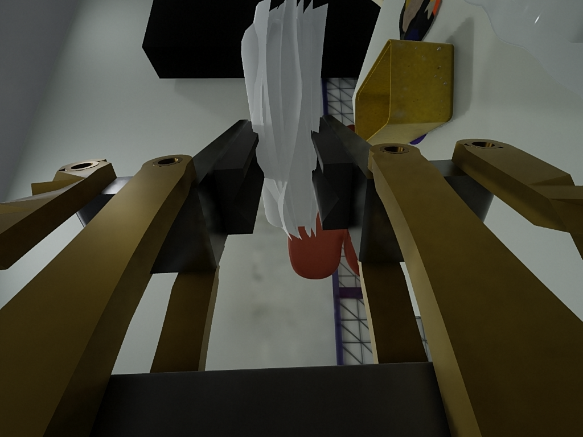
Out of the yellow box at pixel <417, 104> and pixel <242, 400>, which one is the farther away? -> the yellow box at pixel <417, 104>
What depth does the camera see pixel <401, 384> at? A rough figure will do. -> ~0.02 m
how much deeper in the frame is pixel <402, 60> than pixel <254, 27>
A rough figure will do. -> ~0.30 m
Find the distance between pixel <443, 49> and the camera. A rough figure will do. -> ~0.39 m
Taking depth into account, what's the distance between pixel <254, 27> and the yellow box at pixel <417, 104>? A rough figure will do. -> ~0.38 m
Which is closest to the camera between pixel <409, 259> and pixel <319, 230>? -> pixel <409, 259>
